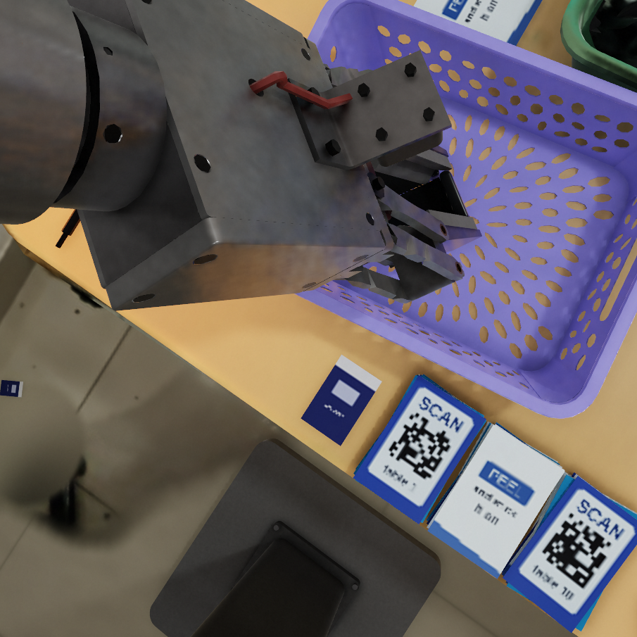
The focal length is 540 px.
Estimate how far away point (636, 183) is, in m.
0.34
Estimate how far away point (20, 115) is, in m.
0.09
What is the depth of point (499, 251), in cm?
36.1
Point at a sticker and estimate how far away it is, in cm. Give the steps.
Pixel: (569, 550)
Edges: (536, 605), (613, 502)
Apparent span = sqrt((613 - 536)**2 + (605 - 502)**2) = 129 px
Real span ~ 7.8 cm
Distance from the camera = focal length * real span / apparent span = 540 * 7.8 / 129 = 32.7 cm
